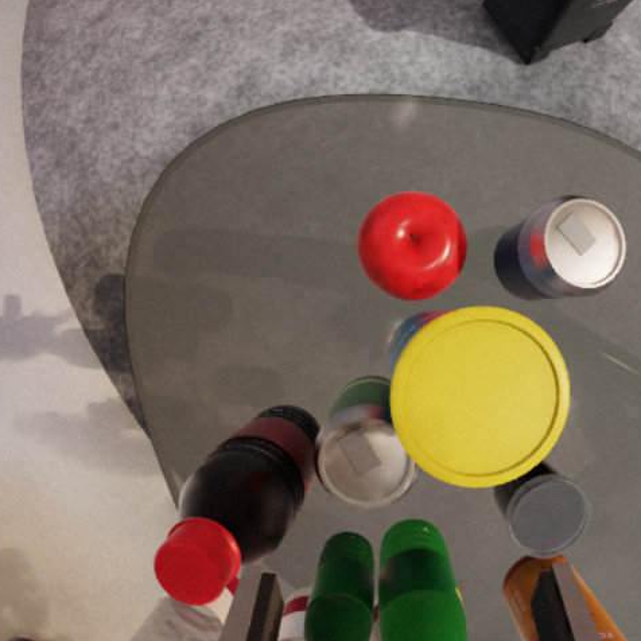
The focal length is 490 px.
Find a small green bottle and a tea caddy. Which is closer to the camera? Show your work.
Small green bottle: pixel (350, 571), depth ≈ 30.9 cm
Tea caddy: pixel (498, 385), depth ≈ 17.6 cm
Depths: 17.6 < 30.9
Answer: tea caddy
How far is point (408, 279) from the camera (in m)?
0.30
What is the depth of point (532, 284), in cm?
29.5
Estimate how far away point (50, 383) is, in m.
0.76
